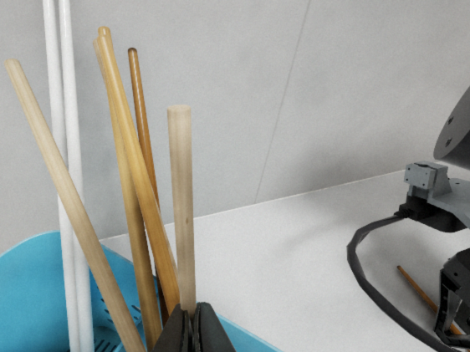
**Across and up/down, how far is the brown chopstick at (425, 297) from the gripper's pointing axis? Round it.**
The gripper should go 9in to the right and 5in down.

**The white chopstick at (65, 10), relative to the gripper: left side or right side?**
My answer: left.

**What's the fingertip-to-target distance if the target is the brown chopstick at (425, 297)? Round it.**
Looks like 11in.

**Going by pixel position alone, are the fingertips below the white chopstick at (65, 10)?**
Yes.

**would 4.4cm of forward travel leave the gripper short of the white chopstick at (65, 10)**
Yes

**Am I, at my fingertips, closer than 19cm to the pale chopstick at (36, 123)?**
Yes

